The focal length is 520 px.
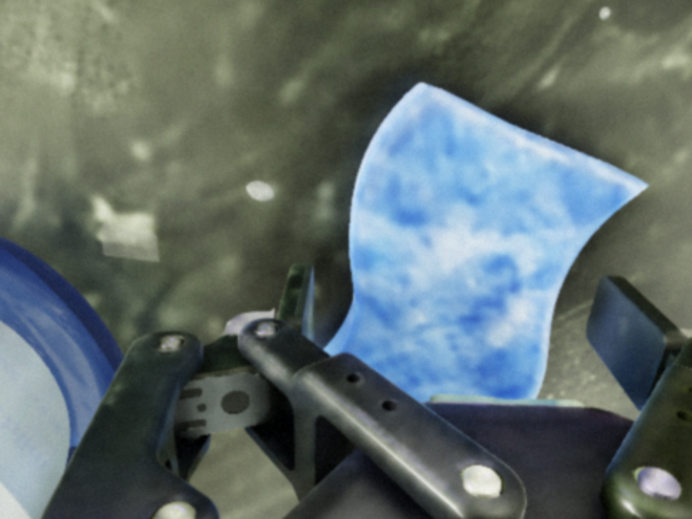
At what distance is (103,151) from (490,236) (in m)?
0.12

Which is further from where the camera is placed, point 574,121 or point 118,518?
point 574,121

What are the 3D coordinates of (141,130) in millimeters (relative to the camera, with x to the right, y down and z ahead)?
(-62, -39, 160)

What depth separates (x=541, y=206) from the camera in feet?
0.47

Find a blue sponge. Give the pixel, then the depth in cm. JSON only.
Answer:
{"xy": [430, 302], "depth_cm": 15.7}

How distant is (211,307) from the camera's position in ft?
0.60

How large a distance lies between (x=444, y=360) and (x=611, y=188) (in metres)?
0.07

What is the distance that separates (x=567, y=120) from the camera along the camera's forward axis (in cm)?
15.4

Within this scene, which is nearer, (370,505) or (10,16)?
(370,505)

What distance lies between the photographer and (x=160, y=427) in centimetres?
8.5

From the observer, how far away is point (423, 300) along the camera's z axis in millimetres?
157

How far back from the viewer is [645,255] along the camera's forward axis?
0.554 ft

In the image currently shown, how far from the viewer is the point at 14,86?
0.16 metres

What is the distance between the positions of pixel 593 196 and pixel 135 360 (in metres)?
0.12

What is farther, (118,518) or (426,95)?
(426,95)

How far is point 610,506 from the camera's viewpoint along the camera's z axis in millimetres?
70

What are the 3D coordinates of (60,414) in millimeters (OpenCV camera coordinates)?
(-83, 45, 152)

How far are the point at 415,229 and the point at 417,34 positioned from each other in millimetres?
55
